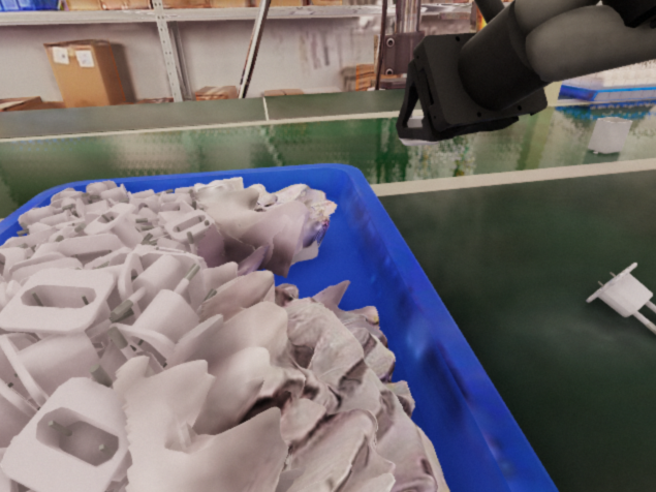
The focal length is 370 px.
How far is the point at (x=493, y=391) from the point at (x=191, y=163)?
1) 13.8 inches
2) 8.7 inches
3) 21.7 inches
4) 34.3 inches
3)
farther from camera: the point at (x=493, y=391) or the point at (x=191, y=163)?
1) the point at (x=191, y=163)
2) the point at (x=493, y=391)
1)
nearer the camera? the point at (x=363, y=343) or the point at (x=590, y=144)
1) the point at (x=363, y=343)
2) the point at (x=590, y=144)
1)
Next: depth of the point at (x=610, y=120) minus depth of the point at (x=114, y=183).
1) 7.3 inches
2) 28.9 inches
3) 14.5 inches
1)
If I'm looking through this camera, how far away is the point at (x=347, y=267)?
1) 21.4 inches
2) 12.2 inches
3) 7.0 inches
4) 4.0 inches
2)
